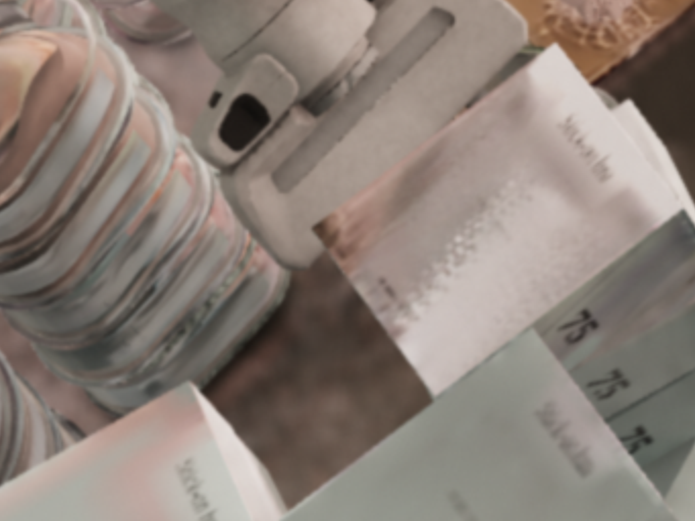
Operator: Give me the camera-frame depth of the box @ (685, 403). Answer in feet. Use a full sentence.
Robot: The estimated depth of the box @ (685, 403) from the camera is 11.5 ft.
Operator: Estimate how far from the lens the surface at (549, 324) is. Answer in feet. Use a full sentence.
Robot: The surface at (549, 324) appears at a camera distance of 11.1 ft.
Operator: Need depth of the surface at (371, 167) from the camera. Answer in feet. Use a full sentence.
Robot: Seen from the camera, the surface at (371, 167) lies at a depth of 11.8 ft.
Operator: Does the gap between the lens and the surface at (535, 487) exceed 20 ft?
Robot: Nope
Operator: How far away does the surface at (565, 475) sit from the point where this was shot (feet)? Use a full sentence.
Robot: The estimated depth of the surface at (565, 475) from the camera is 10.7 ft.
